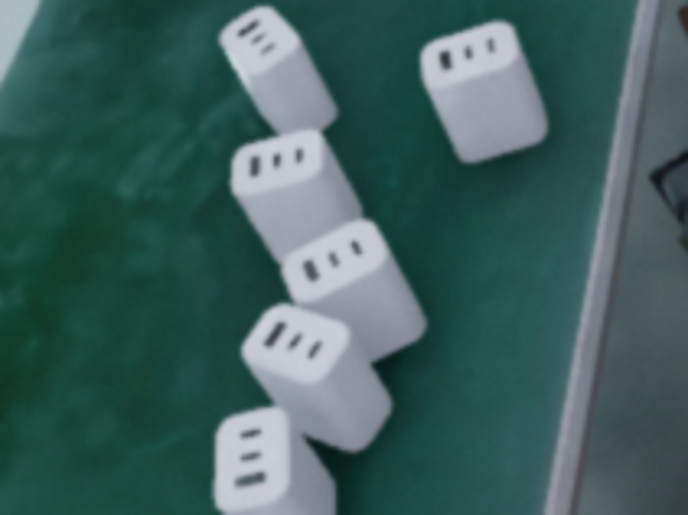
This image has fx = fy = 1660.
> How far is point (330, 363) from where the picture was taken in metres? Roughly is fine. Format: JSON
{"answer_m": 0.63}
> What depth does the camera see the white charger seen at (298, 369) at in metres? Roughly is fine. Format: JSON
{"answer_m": 0.64}
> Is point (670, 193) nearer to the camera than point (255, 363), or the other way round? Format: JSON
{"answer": "point (670, 193)"}
